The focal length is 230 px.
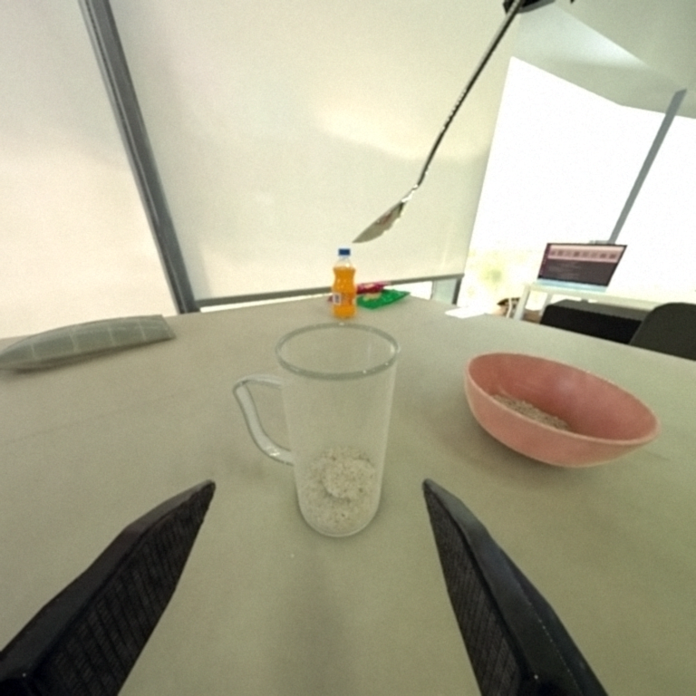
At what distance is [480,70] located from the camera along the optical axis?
12.4 centimetres

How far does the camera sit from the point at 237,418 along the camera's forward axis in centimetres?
24.6

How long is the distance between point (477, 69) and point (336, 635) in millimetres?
304

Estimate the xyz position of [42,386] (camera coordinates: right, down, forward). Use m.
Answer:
(-0.398, 0.050, 0.294)

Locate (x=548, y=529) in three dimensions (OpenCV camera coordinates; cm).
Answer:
(13.6, 12.3, 15.3)

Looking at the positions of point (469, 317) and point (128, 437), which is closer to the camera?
point (128, 437)

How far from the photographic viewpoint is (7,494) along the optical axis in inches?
6.73

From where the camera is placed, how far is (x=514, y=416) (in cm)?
17.3

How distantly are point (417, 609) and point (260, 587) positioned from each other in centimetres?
8.6

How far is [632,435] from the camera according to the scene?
178 millimetres

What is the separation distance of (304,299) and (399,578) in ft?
2.266

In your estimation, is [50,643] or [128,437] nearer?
[50,643]

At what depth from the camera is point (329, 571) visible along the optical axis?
13.3 centimetres

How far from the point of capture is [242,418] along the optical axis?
0.806 ft

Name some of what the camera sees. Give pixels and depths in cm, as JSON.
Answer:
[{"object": "pink bowl", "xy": [623, 420], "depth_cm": 19.3}, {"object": "green snack bag", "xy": [387, 294], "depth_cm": 69.8}, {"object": "orange drink bottle", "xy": [348, 294], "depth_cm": 53.4}, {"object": "glass mug", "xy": [330, 441], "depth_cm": 10.8}, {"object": "silver spoon", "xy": [376, 230], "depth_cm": 14.4}]

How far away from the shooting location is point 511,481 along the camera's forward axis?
184 mm

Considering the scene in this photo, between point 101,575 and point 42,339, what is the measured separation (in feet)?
1.628

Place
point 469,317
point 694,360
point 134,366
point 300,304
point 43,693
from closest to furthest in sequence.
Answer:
point 43,693 → point 134,366 → point 469,317 → point 300,304 → point 694,360
